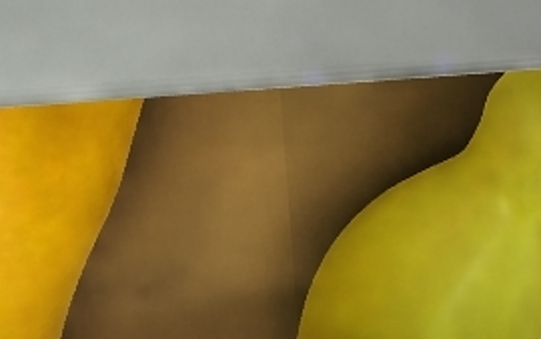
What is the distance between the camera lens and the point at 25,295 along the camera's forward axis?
0.465 feet

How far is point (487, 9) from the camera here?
7.9 centimetres

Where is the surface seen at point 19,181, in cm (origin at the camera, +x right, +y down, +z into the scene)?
(-2.6, 0.1, 13.4)

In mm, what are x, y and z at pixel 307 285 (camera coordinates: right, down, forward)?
(5, 16, 183)

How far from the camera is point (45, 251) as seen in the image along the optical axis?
5.50 inches

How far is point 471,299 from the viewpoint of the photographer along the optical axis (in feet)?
0.491

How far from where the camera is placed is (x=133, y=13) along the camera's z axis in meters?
0.078

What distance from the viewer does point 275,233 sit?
176 millimetres

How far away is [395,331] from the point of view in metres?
0.152

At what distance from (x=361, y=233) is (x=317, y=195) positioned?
0.015 m

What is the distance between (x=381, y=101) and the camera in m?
0.163

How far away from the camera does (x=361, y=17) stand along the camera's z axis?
0.258ft

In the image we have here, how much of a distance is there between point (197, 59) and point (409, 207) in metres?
0.079

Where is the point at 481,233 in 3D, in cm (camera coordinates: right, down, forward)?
(2.4, 0.7, 15.0)
